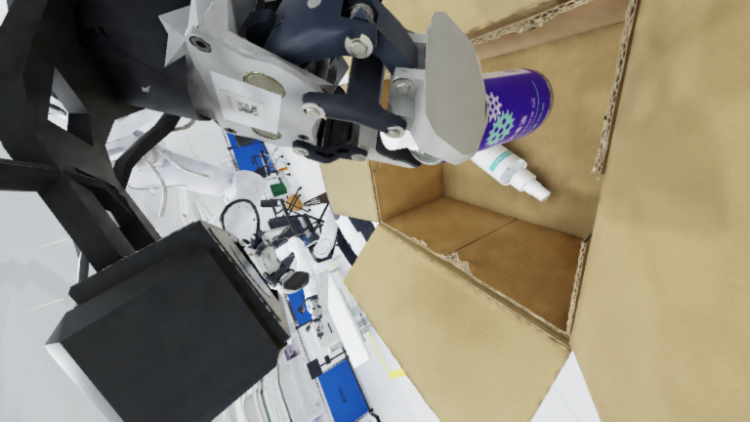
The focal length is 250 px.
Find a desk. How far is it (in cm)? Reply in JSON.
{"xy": [347, 311], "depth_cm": 159.2}
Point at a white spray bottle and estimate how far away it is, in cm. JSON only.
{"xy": [504, 170], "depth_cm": 32.3}
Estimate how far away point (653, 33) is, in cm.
10.2
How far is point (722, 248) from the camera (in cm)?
7.5
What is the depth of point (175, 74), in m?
0.085
